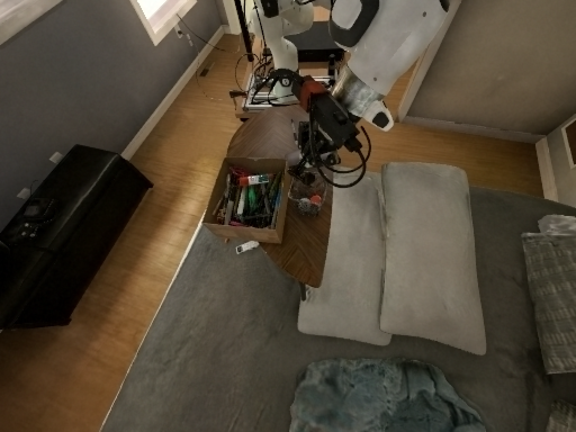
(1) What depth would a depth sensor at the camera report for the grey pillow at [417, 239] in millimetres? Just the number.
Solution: 853
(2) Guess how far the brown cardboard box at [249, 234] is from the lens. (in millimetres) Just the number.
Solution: 619
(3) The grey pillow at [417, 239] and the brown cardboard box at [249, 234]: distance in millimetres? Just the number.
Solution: 653
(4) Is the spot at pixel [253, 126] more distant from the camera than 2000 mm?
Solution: No
